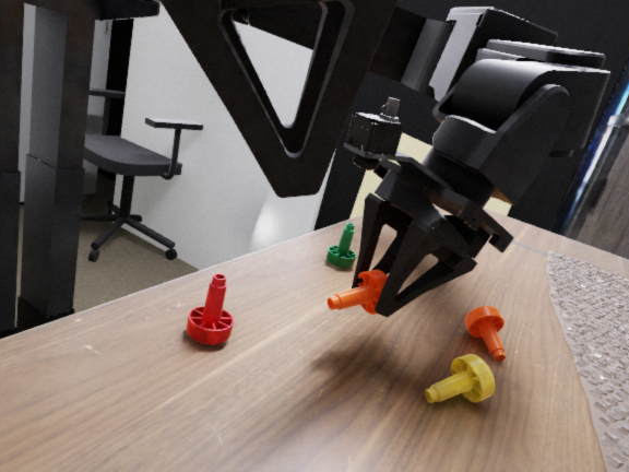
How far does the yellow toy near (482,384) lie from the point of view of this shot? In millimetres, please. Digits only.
344
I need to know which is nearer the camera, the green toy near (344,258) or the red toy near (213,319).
red toy
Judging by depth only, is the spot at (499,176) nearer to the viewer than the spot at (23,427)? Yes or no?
No
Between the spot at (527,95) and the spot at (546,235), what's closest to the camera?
spot at (527,95)
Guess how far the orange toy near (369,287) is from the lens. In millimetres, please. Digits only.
364
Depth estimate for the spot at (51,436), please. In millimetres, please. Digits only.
236
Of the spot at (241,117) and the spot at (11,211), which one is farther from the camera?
spot at (11,211)
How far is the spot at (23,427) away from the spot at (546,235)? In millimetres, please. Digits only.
969
